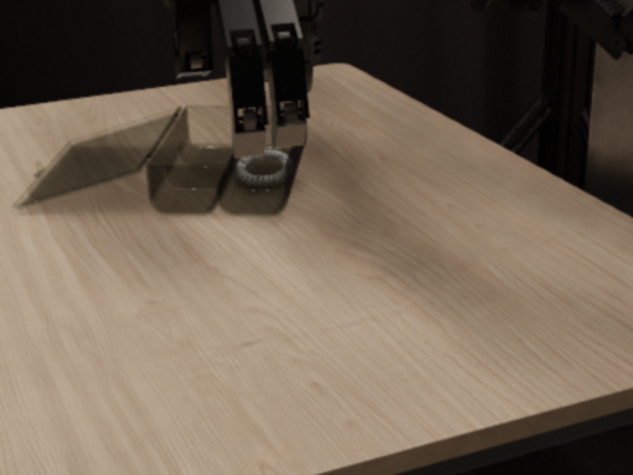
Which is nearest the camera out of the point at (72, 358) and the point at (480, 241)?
point at (72, 358)

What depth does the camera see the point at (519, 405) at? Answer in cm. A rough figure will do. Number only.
71

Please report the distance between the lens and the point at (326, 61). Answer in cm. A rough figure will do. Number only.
245

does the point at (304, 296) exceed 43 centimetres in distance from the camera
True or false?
true

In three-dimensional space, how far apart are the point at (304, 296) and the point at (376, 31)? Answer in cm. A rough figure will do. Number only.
173

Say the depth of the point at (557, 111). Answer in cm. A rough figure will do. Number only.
240

